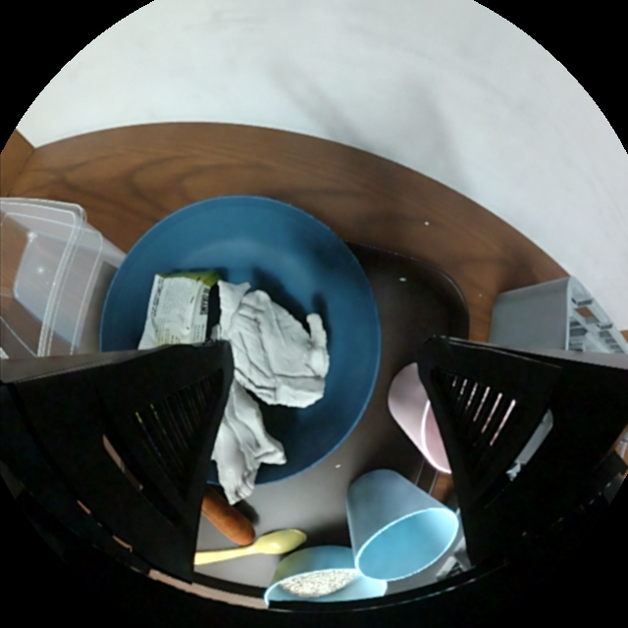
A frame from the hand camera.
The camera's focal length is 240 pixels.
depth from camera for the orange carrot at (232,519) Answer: approx. 0.146 metres
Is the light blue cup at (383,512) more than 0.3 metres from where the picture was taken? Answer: no
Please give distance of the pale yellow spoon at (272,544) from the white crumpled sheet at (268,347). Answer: approx. 0.197 metres
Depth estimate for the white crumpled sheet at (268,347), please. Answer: approx. 0.157 metres
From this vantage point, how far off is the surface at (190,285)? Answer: approx. 0.163 metres
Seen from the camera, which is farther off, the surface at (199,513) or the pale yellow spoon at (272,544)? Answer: the pale yellow spoon at (272,544)
